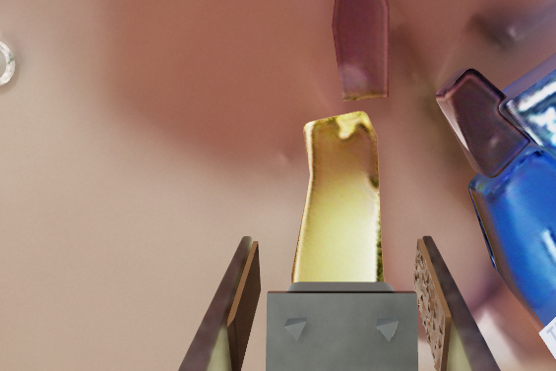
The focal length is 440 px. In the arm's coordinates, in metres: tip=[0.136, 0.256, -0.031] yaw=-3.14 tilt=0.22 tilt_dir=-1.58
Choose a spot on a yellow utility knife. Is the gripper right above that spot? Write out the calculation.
Yellow utility knife: pixel (346, 250)
Going straight down, the gripper lands at: (336, 258)
Error right in the image ~ 0.005 m
Error up in the image ~ 0.004 m
Image right, in the arm's axes = (cos(yaw), sin(yaw)) = (cos(-3.14), sin(-3.14)) = (-1.000, -0.002)
Image up, in the arm's axes = (-sin(yaw), cos(yaw)) = (0.002, -1.000)
Move = error right * image right + error up * image up = 0.005 * (-1.000, -0.002) + 0.004 * (0.002, -1.000) = (-0.005, -0.004) m
Target = tip + move = (0.136, 0.256) + (-0.005, -0.004) = (0.131, 0.252) m
Distance to move = sqrt((-0.005)**2 + (-0.004)**2) = 0.006 m
Lined up (within 0.02 m)? 0.006 < 0.02, so yes
